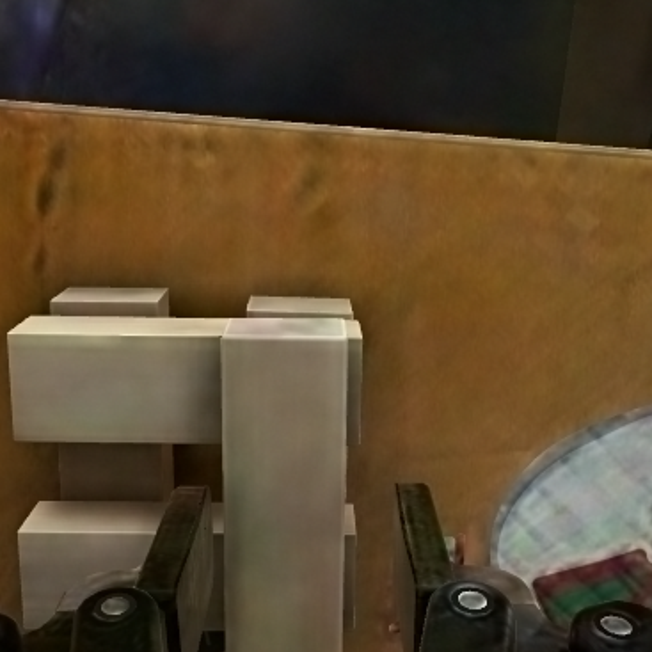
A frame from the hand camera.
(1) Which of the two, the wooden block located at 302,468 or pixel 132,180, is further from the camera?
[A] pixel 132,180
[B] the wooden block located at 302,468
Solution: [A] pixel 132,180
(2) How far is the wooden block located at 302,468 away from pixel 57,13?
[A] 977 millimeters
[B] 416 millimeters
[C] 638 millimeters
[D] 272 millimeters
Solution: [C] 638 millimeters
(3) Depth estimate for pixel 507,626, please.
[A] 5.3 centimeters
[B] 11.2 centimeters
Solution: [B] 11.2 centimeters
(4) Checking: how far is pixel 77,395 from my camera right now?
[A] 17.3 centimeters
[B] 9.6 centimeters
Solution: [A] 17.3 centimeters
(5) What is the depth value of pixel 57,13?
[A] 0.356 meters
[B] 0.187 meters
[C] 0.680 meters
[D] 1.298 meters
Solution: [C] 0.680 meters
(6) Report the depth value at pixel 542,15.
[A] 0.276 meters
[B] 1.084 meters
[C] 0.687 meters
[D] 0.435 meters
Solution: [C] 0.687 meters
